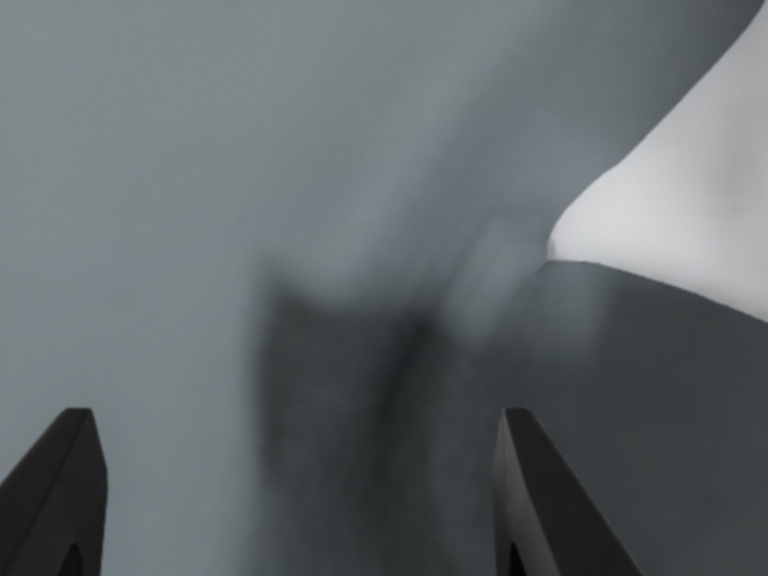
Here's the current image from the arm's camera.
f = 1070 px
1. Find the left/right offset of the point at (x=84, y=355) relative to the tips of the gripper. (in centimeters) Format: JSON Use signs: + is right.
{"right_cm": -3.9}
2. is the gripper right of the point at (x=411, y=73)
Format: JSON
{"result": false}
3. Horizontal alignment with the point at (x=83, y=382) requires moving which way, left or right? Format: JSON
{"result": "left"}
